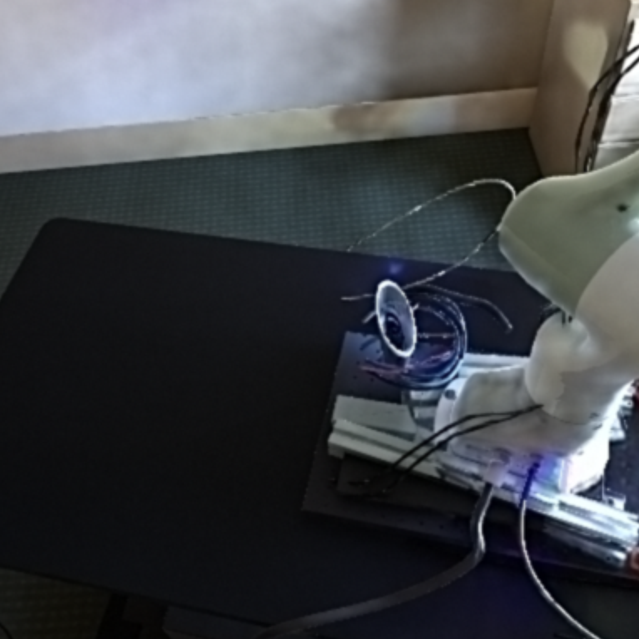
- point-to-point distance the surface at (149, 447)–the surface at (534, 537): 54 cm.
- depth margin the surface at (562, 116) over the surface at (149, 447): 108 cm.
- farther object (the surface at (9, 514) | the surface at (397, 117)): The surface at (397, 117).
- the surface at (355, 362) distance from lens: 114 cm.
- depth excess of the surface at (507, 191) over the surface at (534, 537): 143 cm.
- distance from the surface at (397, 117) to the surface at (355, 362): 156 cm.
